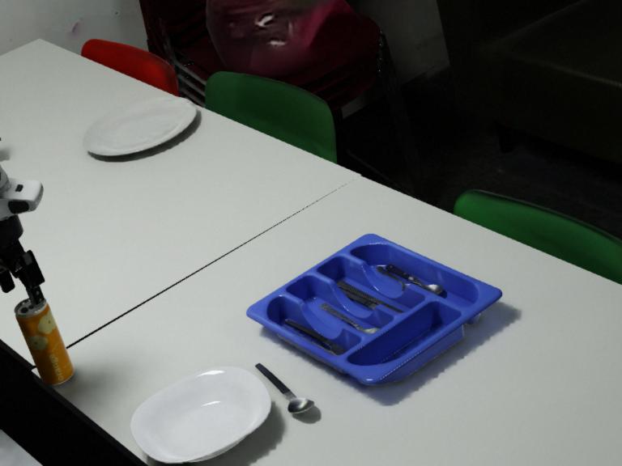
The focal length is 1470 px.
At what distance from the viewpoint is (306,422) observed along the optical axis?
87.37 inches

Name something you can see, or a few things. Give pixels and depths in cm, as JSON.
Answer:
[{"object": "blue cutlery tray", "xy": [449, 310], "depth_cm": 231.8}, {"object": "spoon", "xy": [296, 403], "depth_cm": 226.0}, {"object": "white round plate", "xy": [176, 114], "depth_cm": 327.0}, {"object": "orange drink can", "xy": [51, 365], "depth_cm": 244.9}]

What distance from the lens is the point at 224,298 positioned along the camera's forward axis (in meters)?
2.58

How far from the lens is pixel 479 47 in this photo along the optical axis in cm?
404.1

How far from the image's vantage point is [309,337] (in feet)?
7.90

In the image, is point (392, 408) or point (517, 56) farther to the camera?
point (517, 56)

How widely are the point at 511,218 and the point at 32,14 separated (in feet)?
6.19

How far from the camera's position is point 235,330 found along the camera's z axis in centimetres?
248.3

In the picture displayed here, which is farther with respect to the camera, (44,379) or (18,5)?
(18,5)

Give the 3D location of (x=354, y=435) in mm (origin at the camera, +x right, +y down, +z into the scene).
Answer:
(64, 299, 2165)

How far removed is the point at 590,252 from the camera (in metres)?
2.46

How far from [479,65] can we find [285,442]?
2106 mm

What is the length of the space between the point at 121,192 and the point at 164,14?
113.7cm

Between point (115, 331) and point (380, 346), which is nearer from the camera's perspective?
point (380, 346)

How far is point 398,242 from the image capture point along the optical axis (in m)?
2.60

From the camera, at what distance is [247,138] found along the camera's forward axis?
310.6cm

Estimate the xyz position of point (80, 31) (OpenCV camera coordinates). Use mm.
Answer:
(-645, -563, 4105)

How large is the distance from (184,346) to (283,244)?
0.32 metres
